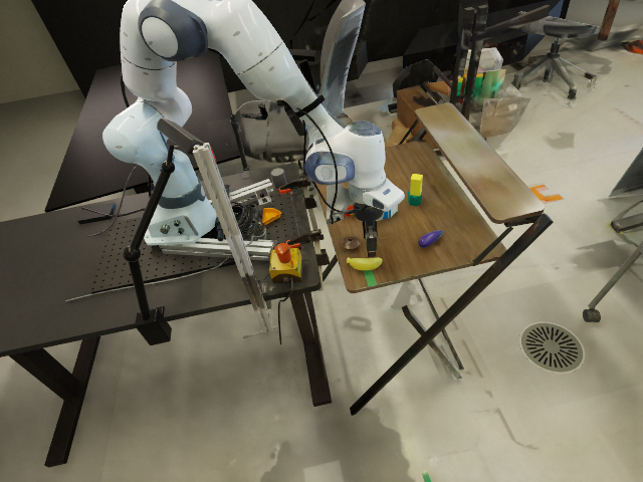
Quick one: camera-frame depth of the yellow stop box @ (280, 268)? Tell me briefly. Maybe 1.08 metres.
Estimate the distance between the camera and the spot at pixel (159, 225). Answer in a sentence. The depth is 1.18 metres.
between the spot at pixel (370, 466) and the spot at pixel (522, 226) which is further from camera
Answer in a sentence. The spot at pixel (522, 226) is the farther one.
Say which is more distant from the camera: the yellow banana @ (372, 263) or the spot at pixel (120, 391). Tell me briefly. Probably the spot at pixel (120, 391).
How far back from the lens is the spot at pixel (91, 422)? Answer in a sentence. It's about 1.66 metres away.
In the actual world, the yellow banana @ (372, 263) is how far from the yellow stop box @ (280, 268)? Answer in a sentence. It comes to 0.25 metres.
